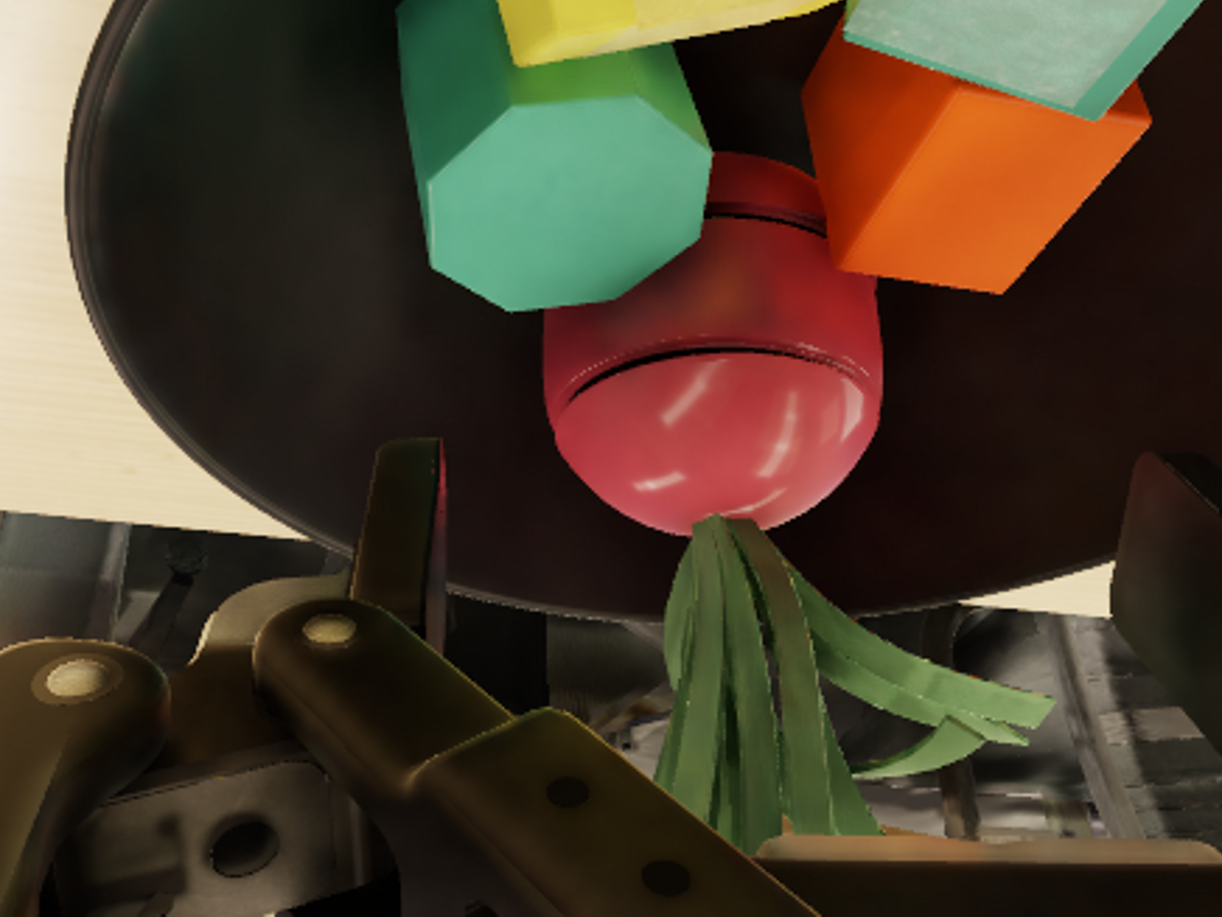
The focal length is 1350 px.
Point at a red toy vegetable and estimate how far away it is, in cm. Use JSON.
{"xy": [732, 769], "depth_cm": 19.3}
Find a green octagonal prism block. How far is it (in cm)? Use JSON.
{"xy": [612, 192], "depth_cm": 17.5}
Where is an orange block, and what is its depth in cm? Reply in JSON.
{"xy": [1001, 178], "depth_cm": 17.7}
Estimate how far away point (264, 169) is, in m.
0.19
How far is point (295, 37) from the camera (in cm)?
18.5
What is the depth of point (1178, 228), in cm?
20.5
